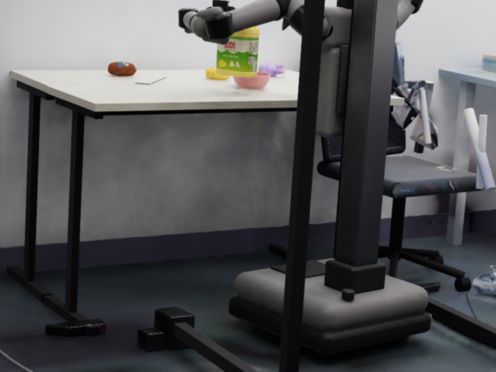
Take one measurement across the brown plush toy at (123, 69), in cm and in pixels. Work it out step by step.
Real size ≈ 10.1 cm
Endpoints: (107, 69), (136, 69)
Size in pixels = 136 - 107 = 29 px
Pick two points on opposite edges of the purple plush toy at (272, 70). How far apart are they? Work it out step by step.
Real size ≈ 10.1 cm
Endpoints: (258, 70), (284, 70)
Size in pixels = 284 - 258 = 26 px
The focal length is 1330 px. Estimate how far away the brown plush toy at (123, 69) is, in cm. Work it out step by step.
Depth = focal length · real size / size in pixels = 1330 · 10.1 / 29 = 463.2 cm
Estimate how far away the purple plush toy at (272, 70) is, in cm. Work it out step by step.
Depth = focal length · real size / size in pixels = 1330 · 10.1 / 26 = 516.7 cm
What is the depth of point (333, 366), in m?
4.10
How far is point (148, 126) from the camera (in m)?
5.08
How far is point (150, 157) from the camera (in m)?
5.11
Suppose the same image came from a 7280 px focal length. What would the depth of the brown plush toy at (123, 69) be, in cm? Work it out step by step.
Depth = focal length · real size / size in pixels = 7280 · 10.1 / 29 = 2535.4 cm
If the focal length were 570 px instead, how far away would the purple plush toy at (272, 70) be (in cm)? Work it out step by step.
Depth = focal length · real size / size in pixels = 570 · 10.1 / 26 = 221.4 cm
